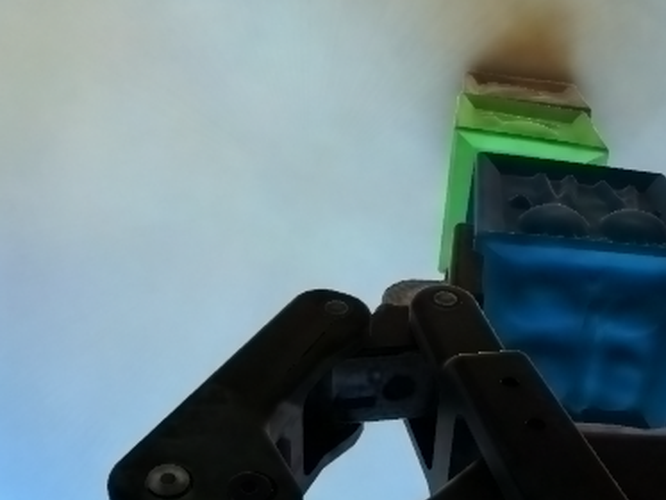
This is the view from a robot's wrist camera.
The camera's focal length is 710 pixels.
depth order the spot at pixel (402,497) vs the hollow block at (490,86) - farther = spot at pixel (402,497)
depth order the spot at pixel (463,122) vs the spot at pixel (256,236) - farther = spot at pixel (256,236)
depth order the spot at pixel (641,61) vs the spot at pixel (33,243) - farther = spot at pixel (33,243)
depth order the spot at pixel (22,363) vs the spot at pixel (375,68) - farther = spot at pixel (22,363)
